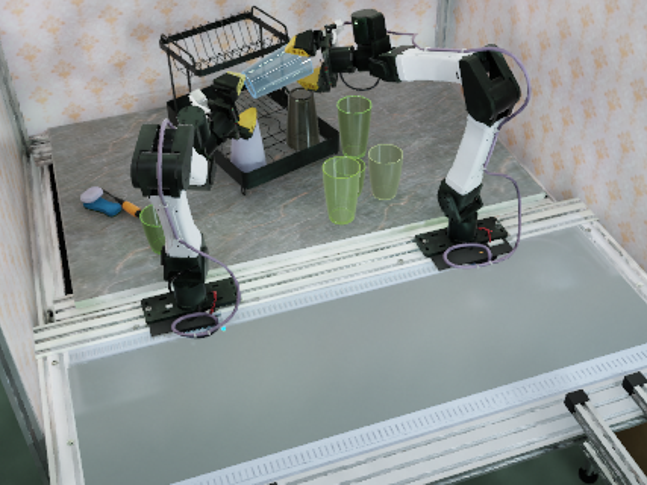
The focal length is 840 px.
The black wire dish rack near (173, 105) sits 222 cm from the camera.
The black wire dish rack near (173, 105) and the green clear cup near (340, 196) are 62 cm apart.
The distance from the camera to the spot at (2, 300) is 138 cm.
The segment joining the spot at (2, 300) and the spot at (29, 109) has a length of 96 cm.
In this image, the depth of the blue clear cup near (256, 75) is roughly 180 cm.
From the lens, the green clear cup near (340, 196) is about 185 cm away.
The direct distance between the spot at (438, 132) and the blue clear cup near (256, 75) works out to 59 cm.
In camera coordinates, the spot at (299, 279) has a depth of 179 cm.
